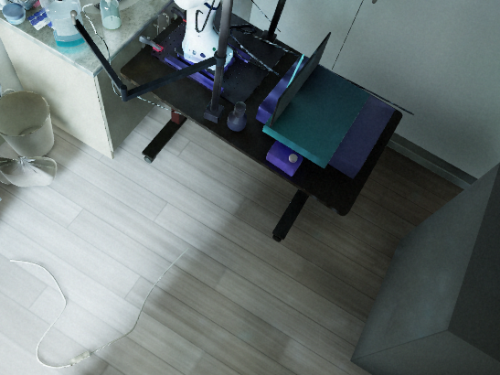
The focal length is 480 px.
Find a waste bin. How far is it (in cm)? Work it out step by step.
Pixel: (32, 139)
Edges: (6, 141), (47, 102)
Span in pixels = √((47 - 6)² + (141 - 102)²) = 57 px
True span ≈ 26.1 cm
Depth = focal length × true span / span in pixels = 480 × 26.1 / 57 = 219.8 cm
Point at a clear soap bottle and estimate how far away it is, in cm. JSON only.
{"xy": [109, 14], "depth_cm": 187.2}
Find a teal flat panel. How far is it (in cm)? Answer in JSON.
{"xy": [327, 96], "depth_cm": 193.9}
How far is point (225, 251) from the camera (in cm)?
240.8
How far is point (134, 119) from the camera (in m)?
2.489
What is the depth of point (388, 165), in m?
2.838
